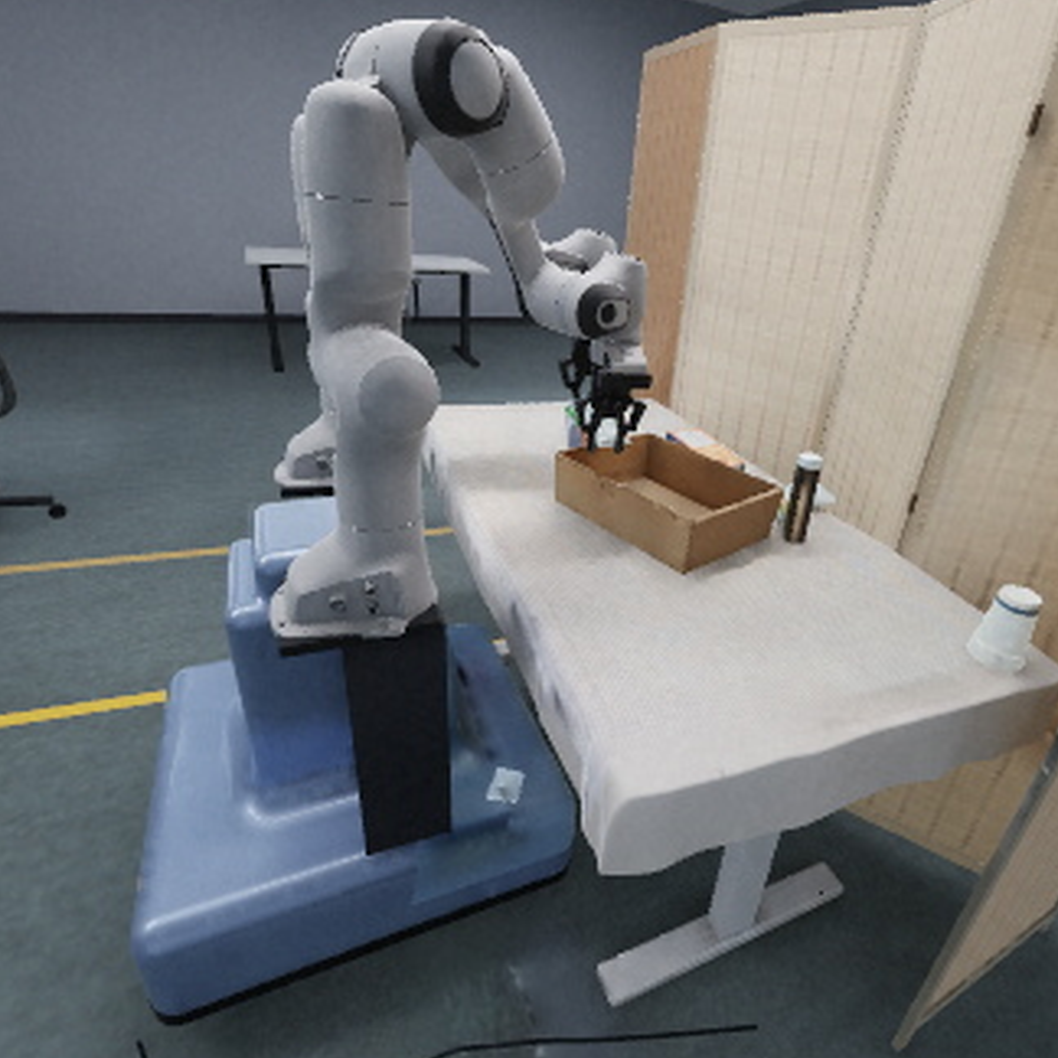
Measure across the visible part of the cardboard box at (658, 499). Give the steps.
Physical span ~ 42.5 cm
Endpoints: (555, 456), (758, 541)
Span in pixels = sqrt((758 - 555)**2 + (541 - 456)**2) = 220 px
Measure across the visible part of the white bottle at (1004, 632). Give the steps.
Physical span ~ 9.3 cm
Endpoints: (991, 665), (1015, 607)
Span in pixels = sqrt((1015 - 991)**2 + (665 - 607)**2) = 63 px
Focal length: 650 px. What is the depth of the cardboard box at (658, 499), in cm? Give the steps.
Depth = focal length * physical span / span in pixels = 650 * 42.5 / 220 = 125.6 cm
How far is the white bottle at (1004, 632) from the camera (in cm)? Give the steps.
Depth = focal length * physical span / span in pixels = 650 * 9.3 / 63 = 96.0 cm
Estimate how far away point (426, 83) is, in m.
0.654
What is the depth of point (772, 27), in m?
1.512
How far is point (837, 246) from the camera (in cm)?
155.7
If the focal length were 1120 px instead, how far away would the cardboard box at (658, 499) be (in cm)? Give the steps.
Depth = focal length * physical span / span in pixels = 1120 * 42.5 / 220 = 216.4 cm
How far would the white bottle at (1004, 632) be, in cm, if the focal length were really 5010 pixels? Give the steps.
Depth = focal length * physical span / span in pixels = 5010 * 9.3 / 63 = 739.6 cm
